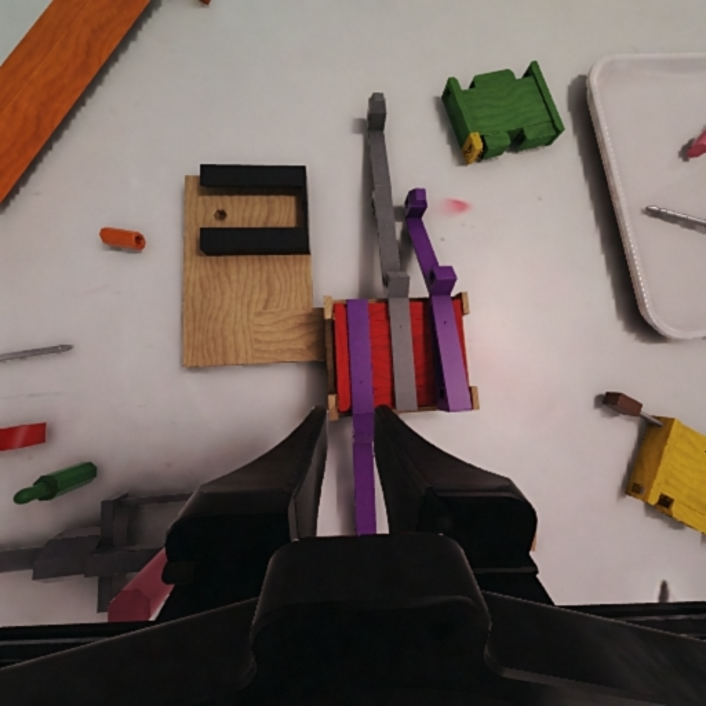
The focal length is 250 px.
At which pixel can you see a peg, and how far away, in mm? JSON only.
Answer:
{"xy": [80, 477], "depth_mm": 156}

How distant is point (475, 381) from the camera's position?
0.20m

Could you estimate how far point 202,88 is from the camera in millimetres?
202

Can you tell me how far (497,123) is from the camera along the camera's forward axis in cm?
20.4

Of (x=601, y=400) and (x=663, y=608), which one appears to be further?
(x=601, y=400)

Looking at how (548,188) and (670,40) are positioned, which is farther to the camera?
(670,40)

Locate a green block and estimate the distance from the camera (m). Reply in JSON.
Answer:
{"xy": [472, 111], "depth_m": 0.204}

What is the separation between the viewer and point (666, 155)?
225mm

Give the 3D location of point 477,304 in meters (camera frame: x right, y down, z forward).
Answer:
(0.103, -0.040, 0.202)

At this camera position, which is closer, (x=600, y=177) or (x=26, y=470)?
(x=26, y=470)

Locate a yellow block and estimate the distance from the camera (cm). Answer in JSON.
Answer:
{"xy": [673, 491], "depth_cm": 18.4}

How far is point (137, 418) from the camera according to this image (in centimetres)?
17.3

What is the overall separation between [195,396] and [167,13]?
1.055ft

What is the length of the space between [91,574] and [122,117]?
31.8cm

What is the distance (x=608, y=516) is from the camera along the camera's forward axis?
192 mm

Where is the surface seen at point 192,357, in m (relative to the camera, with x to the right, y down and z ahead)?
(-0.112, 0.003, 0.171)

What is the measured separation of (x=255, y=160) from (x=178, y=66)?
0.10 metres

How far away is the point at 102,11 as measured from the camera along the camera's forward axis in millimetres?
175

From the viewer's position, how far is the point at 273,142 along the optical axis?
0.20m

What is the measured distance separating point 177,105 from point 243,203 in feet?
0.35
